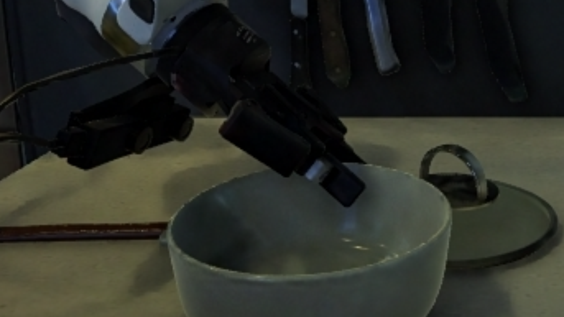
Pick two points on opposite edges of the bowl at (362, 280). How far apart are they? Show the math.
Actual size ≈ 15.7 cm
Edge pixels: (174, 278), (447, 255)
Apparent size = √((447 − 174)² + (278 − 255)²) = 274 px
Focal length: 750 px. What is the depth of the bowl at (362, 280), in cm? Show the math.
Distance from the camera = focal length × actual size / apparent size = 750 × 15.7 / 274 = 43.0 cm
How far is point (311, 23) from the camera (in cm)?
91.9
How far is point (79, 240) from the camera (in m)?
0.602
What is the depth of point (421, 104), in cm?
91.8
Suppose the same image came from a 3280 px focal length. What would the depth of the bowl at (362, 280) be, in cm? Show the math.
Distance from the camera = focal length × actual size / apparent size = 3280 × 15.7 / 274 = 187.9 cm
